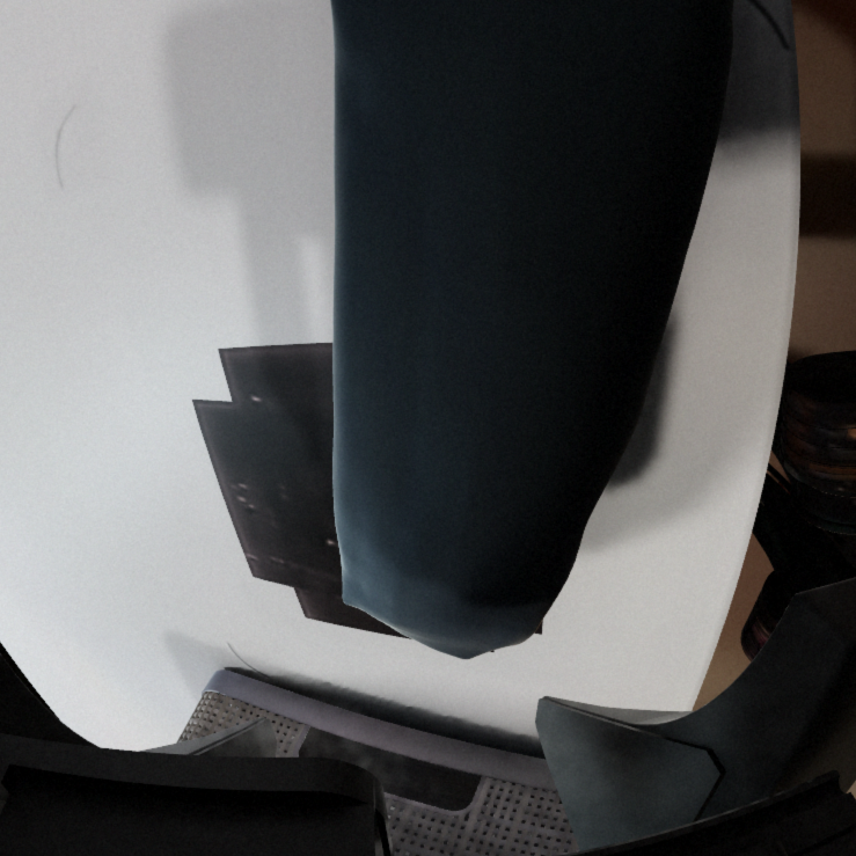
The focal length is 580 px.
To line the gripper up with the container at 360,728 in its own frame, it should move 1 in to the left and 5 in down.
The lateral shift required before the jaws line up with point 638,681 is 4 in to the right.
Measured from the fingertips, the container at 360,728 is 7 in away.
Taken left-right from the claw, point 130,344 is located 4 in to the left.
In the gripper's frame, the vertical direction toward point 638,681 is down.
